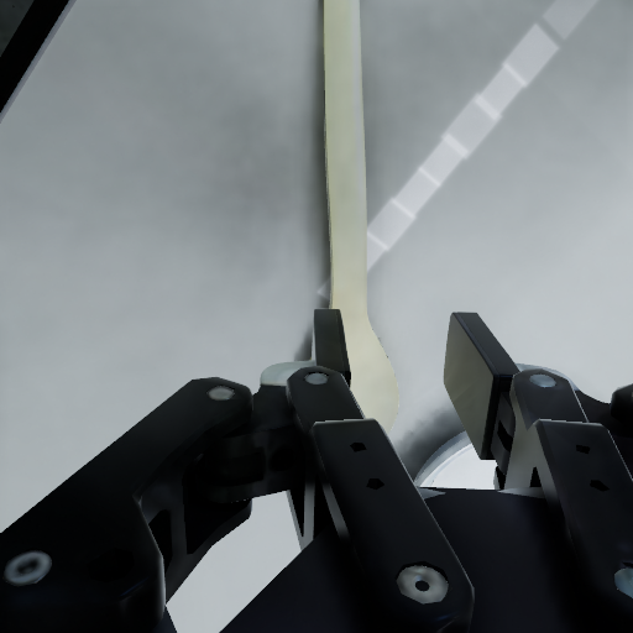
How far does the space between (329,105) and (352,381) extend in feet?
0.306

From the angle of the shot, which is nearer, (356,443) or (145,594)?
(145,594)

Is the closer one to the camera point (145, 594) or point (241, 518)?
point (145, 594)

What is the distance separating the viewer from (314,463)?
0.102m

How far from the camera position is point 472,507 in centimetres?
9.7

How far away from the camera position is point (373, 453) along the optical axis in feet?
0.317

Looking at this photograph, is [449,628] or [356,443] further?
[356,443]

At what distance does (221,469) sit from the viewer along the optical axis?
122mm

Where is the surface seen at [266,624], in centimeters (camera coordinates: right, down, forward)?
(-0.6, 3.6, 7.6)

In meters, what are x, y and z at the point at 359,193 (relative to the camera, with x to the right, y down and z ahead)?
(0.013, -0.036, 0.191)

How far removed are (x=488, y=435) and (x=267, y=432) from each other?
0.169 feet

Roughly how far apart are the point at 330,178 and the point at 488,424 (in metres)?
0.086

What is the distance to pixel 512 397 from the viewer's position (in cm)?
12.8

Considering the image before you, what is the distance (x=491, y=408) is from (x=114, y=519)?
0.271ft

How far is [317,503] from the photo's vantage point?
0.341 ft

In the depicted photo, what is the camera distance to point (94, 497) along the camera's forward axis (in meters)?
0.091

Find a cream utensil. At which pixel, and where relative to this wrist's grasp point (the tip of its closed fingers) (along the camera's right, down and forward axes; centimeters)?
(375,377), offset (0.0, 1.4, 5.1)

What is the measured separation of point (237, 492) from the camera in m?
0.122
